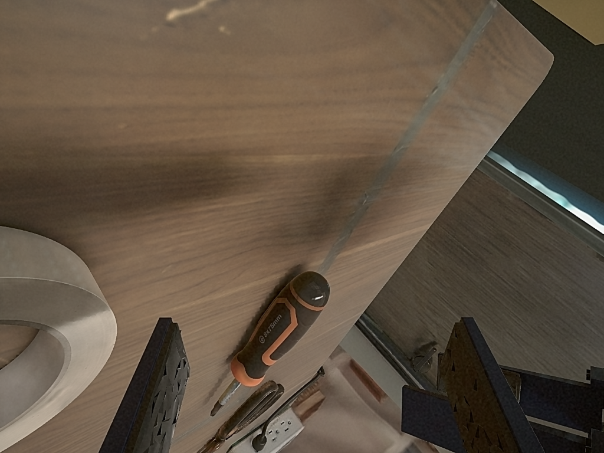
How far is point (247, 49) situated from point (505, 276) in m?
1.710

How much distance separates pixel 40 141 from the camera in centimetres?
11.6

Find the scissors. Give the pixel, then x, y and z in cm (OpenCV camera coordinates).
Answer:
(250, 414), at (-6.7, 24.7, 50.6)

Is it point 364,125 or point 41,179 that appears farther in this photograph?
point 364,125

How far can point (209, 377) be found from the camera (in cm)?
34.6

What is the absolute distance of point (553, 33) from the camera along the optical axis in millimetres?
1310

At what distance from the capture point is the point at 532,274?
60.00 inches

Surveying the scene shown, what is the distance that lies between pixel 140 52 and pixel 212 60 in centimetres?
2.6

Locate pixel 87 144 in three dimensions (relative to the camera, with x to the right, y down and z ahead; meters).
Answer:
(-0.070, -0.027, 0.126)

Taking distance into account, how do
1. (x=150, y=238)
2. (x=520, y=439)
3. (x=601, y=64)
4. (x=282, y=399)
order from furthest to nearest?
1. (x=601, y=64)
2. (x=282, y=399)
3. (x=150, y=238)
4. (x=520, y=439)

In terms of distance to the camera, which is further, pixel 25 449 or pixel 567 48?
pixel 567 48

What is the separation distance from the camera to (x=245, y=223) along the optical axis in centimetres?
21.8

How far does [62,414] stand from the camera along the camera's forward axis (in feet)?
0.746

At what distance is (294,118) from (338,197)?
9.8 centimetres

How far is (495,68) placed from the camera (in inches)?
11.79

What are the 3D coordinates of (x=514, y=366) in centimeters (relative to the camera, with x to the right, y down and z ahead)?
(89.4, 59.1, 162.7)

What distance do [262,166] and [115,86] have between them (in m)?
0.083

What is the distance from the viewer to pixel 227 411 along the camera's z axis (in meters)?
0.464

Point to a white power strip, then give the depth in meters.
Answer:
(281, 437), 0.662 meters
